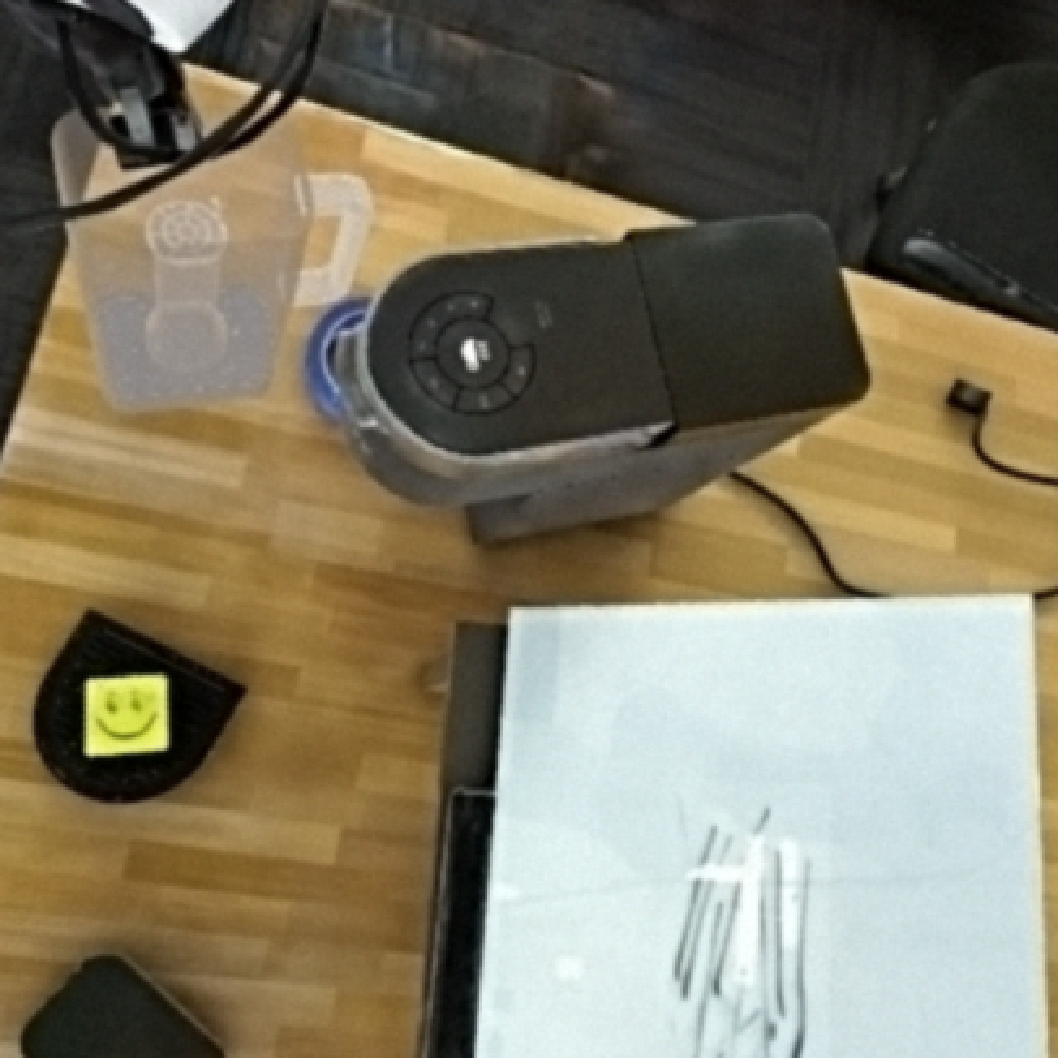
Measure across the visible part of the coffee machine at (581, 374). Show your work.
Real size ~ 30.5 cm
Edges: (341, 418), (856, 324)
Size in the image = sqrt((856 - 341)**2 + (418 - 324)**2) = 524 px
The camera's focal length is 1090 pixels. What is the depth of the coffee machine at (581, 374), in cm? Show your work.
Depth = focal length * real size / size in the image = 1090 * 30.5 / 524 = 63.4 cm
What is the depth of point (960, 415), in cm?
104.3
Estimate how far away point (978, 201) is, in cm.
145.1
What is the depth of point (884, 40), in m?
2.09
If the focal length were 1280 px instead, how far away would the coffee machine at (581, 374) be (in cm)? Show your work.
Depth = focal length * real size / size in the image = 1280 * 30.5 / 524 = 74.5 cm
